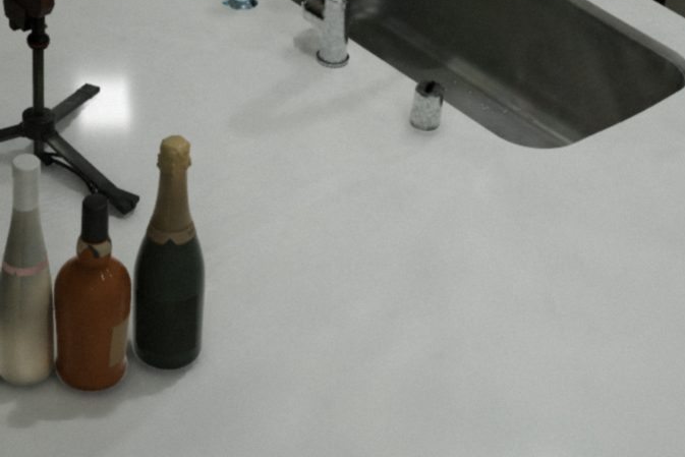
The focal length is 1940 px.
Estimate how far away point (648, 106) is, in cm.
316.0
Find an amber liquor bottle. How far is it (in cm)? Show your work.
Position in the image: (84, 325)
Edges: (54, 292), (131, 292)
Apparent size = 131 - 54 = 77 px
True size ≈ 8.9 cm
Distance = focal length * true size / apparent size = 1940 * 8.9 / 77 = 224.2 cm
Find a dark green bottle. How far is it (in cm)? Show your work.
Position in the image: (170, 266)
Edges: (137, 252), (203, 253)
Apparent size = sqrt((203 - 137)^2 + (253 - 252)^2) = 66 px
True size ≈ 7.7 cm
Distance = focal length * true size / apparent size = 1940 * 7.7 / 66 = 226.3 cm
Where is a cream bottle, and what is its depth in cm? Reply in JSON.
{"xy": [30, 365], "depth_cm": 229.3}
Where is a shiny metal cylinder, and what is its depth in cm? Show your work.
Position in the image: (430, 93)
Edges: (423, 131), (429, 80)
Apparent size = sqrt((429 - 423)^2 + (131 - 80)^2) = 51 px
True size ≈ 7.4 cm
Distance = focal length * true size / apparent size = 1940 * 7.4 / 51 = 281.5 cm
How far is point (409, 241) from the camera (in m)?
2.618
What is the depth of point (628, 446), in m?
2.336
